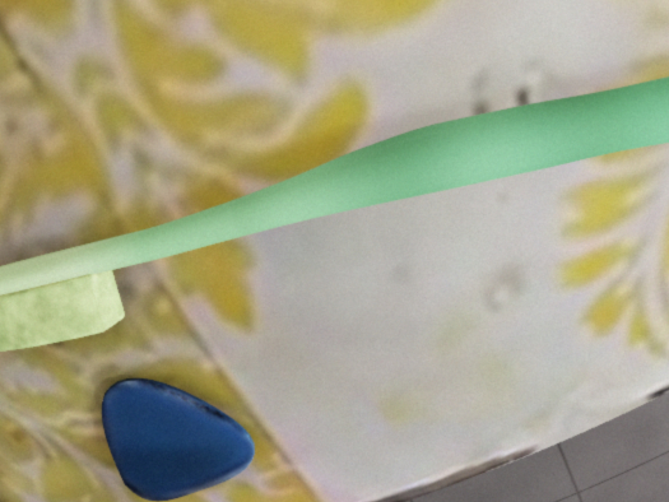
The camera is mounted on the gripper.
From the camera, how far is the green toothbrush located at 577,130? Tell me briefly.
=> It's about 3.2 inches away.
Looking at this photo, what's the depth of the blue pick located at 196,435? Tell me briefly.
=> The blue pick located at 196,435 sits about 4.7 inches away.
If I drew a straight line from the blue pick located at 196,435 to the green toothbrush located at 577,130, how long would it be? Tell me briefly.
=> ~3.5 inches
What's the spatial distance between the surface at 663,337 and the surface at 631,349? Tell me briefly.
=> The distance is about 0.3 inches.
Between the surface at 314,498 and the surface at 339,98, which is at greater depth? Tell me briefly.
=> Probably the surface at 314,498.
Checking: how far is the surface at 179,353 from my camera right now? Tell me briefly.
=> Estimated at 4.4 inches.
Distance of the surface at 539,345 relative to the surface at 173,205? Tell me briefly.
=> They're about 2.8 inches apart.
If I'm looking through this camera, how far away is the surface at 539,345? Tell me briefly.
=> Close to 4.4 inches.
